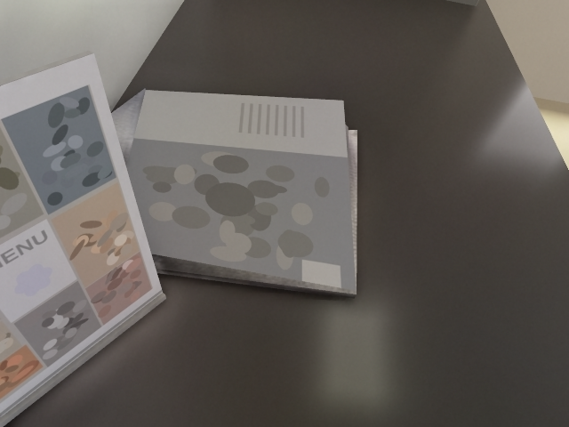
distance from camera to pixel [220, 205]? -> It's roughly 0.415 m from the lens.
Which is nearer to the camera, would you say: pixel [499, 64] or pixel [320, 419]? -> Pixel [320, 419] is nearer.
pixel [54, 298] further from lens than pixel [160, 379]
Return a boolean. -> false
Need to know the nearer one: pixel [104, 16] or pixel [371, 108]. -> Pixel [104, 16], it seems.
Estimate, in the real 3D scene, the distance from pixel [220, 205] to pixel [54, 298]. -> roughly 0.183 m
